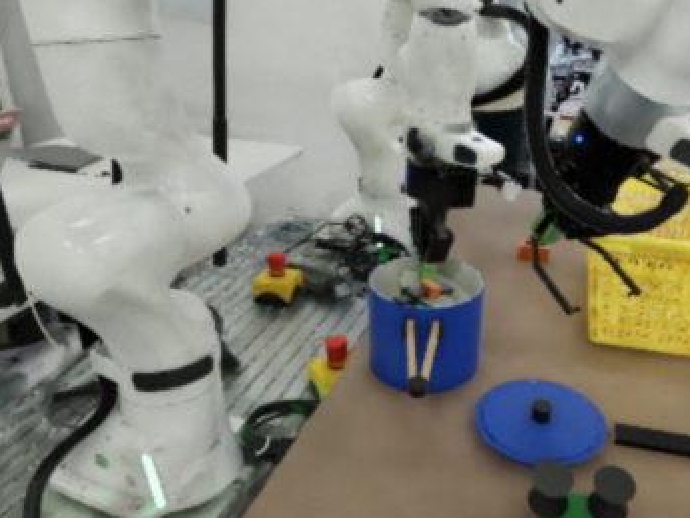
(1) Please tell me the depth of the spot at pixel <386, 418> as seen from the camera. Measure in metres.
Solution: 0.777 m.
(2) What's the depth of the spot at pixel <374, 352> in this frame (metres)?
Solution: 0.845 m.
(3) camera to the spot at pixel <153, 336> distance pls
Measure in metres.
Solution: 0.711 m.
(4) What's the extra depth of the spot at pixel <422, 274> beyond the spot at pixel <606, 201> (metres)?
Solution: 0.309 m.
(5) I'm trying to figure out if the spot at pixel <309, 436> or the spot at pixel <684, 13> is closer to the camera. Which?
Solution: The spot at pixel <684, 13>.
